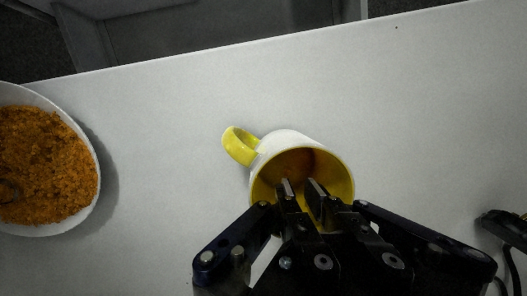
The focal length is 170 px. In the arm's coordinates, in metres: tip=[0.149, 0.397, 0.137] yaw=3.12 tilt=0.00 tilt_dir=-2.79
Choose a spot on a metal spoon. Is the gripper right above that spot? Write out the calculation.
Metal spoon: pixel (11, 185)
Spot straight below the gripper: (287, 170)
Gap right in the image: about -0.337 m
Gap up in the image: about -0.016 m
Image right, in the arm's axes = (cos(yaw), sin(yaw)) = (cos(3.12), sin(3.12)) = (-1.000, 0.022)
Image up, in the arm's axes = (-sin(yaw), cos(yaw)) = (-0.022, -1.000)
Move = gap right * image right + gap up * image up = -0.337 * (-1.000, 0.022) + (-0.016) * (-0.022, -1.000) = (0.337, 0.009) m
Goal = tip + move = (0.149, 0.397) + (0.337, 0.009) = (0.486, 0.406) m
Length of the move = sqrt(0.337^2 + 0.009^2) = 0.337 m
Lined up (within 0.02 m)? 0.337 >= 0.02, so no
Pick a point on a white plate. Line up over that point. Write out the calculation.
White plate: pixel (61, 164)
Spot straight below the gripper: (287, 170)
Gap right in the image: about -0.269 m
Gap up in the image: about 0.011 m
Image right, in the arm's axes = (cos(yaw), sin(yaw)) = (cos(3.12), sin(3.12)) = (-1.000, 0.022)
Image up, in the arm's axes = (-sin(yaw), cos(yaw)) = (-0.022, -1.000)
Move = gap right * image right + gap up * image up = -0.269 * (-1.000, 0.022) + 0.011 * (-0.022, -1.000) = (0.269, -0.017) m
Goal = tip + move = (0.149, 0.397) + (0.269, -0.017) = (0.418, 0.380) m
Length of the move = sqrt(0.269^2 + (-0.017)^2) = 0.270 m
Lined up before moving (within 0.02 m)? 0.270 >= 0.02, so no
